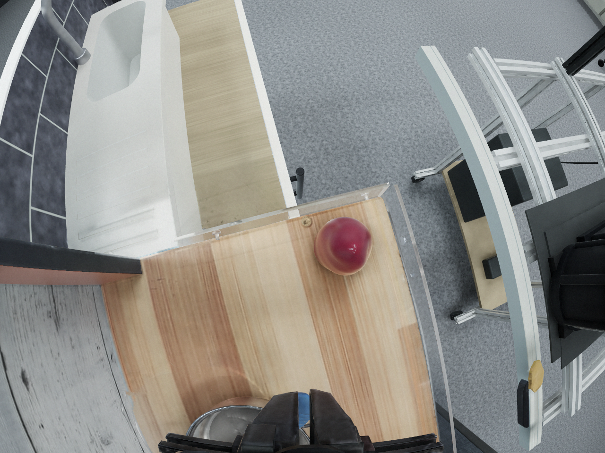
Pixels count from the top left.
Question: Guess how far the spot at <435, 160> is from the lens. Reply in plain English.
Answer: That's 870 mm.

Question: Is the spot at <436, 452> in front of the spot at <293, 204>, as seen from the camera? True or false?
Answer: True

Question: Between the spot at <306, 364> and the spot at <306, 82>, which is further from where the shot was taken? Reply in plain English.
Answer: The spot at <306, 82> is more distant.

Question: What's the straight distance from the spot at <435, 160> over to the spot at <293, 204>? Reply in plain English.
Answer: I'd say 723 mm.

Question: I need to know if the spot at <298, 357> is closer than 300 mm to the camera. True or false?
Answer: True

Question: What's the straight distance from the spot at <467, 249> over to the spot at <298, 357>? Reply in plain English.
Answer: That's roughly 720 mm.

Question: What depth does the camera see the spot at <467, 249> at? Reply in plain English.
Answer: I'd estimate 738 mm.

